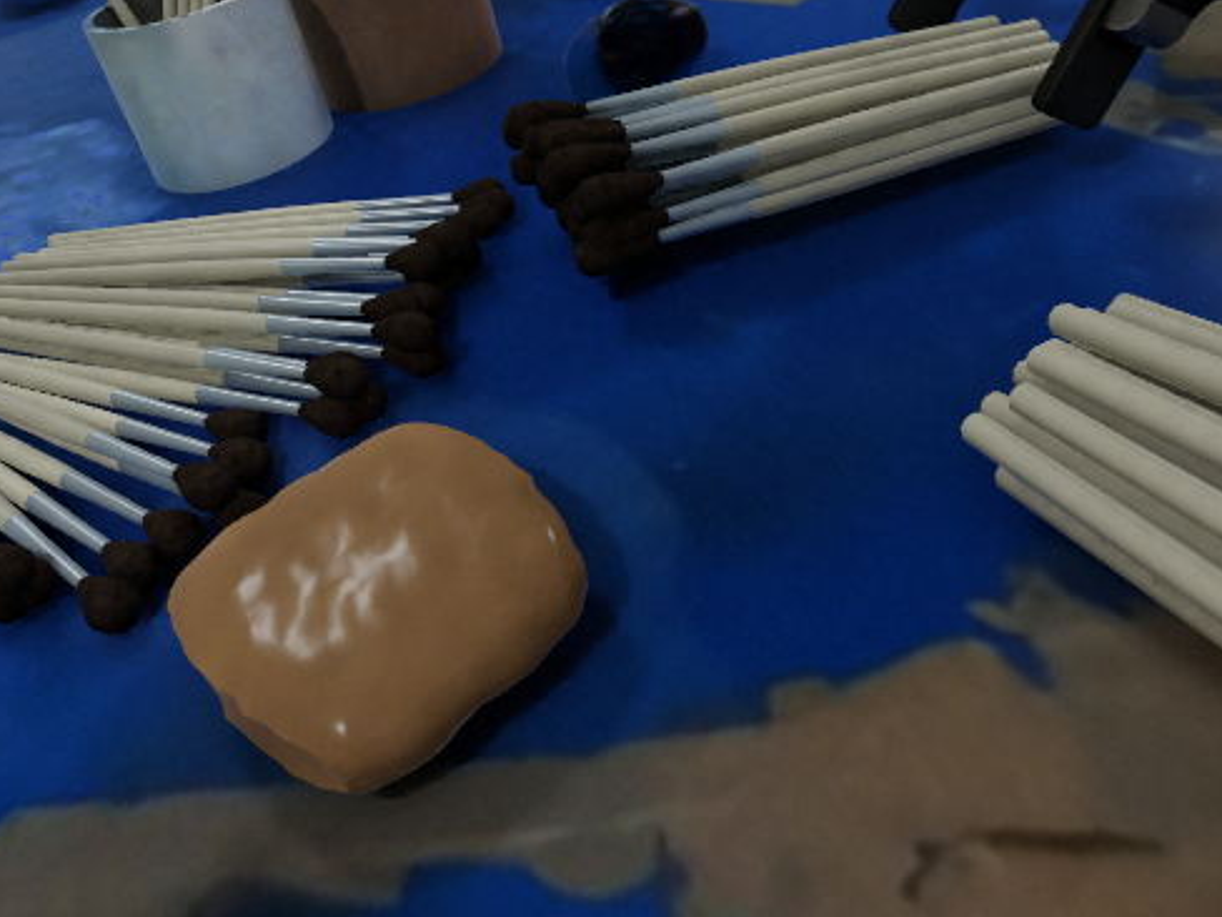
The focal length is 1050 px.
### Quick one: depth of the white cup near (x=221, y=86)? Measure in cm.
around 42.7 centimeters

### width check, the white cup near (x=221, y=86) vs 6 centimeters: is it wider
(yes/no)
yes

